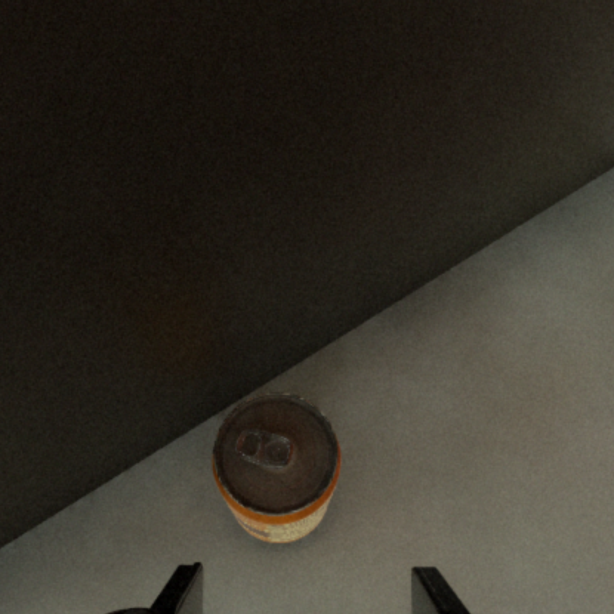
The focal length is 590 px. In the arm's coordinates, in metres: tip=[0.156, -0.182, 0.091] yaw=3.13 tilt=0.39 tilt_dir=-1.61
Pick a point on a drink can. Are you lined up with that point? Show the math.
Drink can: at (272, 477)
Where the gripper would land: (297, 598)
Error right in the picture ≈ -0.013 m
Error up in the picture ≈ 0.047 m
Picture right, in the arm's axes = (cos(yaw), sin(yaw)) = (cos(3.13), sin(3.13)) = (-1.000, 0.012)
Picture up, in the arm's axes = (-sin(yaw), cos(yaw)) = (-0.012, -1.000)
Move = error right × picture right + error up × picture up = -0.013 × (-1.000, 0.012) + 0.047 × (-0.012, -1.000) = (0.012, -0.047) m
Target = tip + move = (0.156, -0.182) + (0.012, -0.047) = (0.168, -0.229) m
Distance to move = √(0.012² + (-0.047)²) = 0.049 m
Lined up (within 0.02 m)? 0.049 ≥ 0.02, so no
